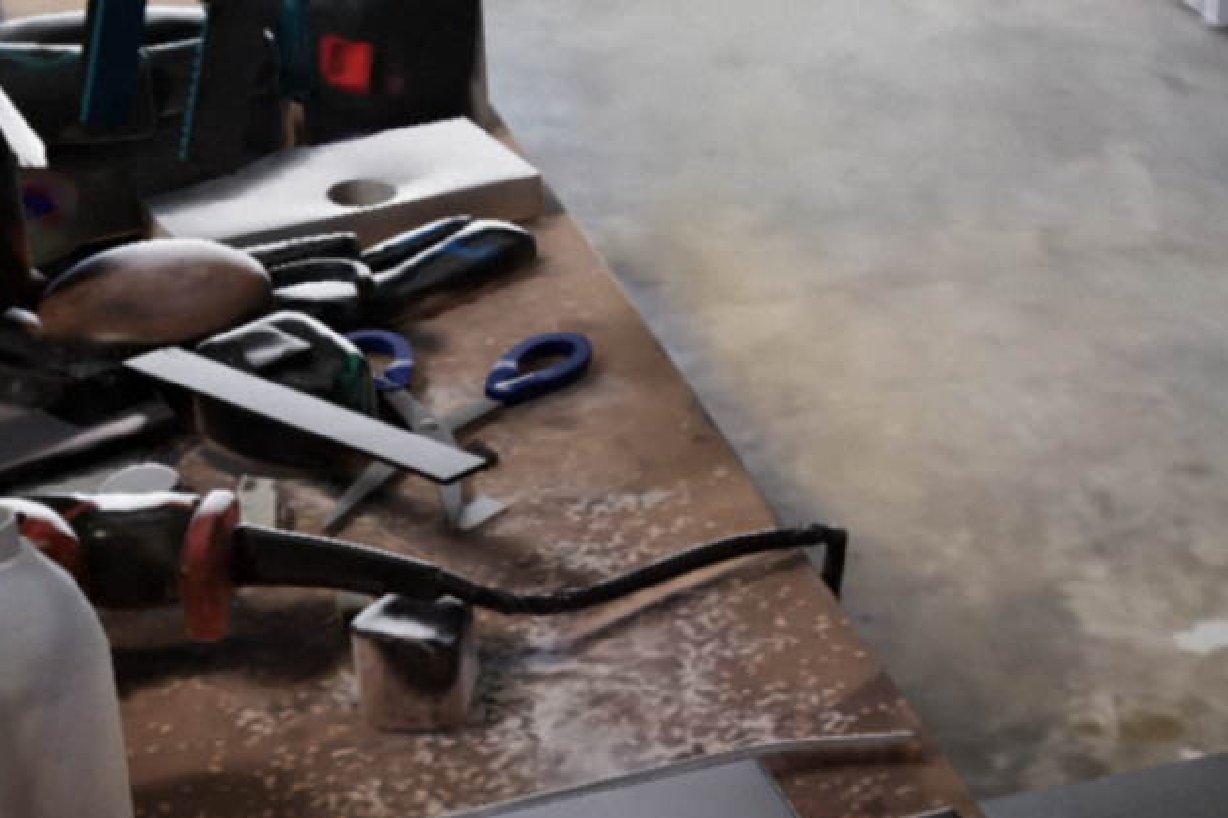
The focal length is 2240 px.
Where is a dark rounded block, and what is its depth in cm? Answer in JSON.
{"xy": [401, 638], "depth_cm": 64.7}
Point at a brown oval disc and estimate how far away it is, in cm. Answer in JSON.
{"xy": [134, 279], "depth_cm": 84.2}
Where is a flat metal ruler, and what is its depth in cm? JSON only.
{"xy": [254, 393], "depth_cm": 76.2}
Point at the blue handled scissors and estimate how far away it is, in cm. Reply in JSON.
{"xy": [507, 393], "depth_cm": 83.9}
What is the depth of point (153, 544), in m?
0.666
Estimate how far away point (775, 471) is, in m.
2.443
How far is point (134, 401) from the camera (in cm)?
82.1
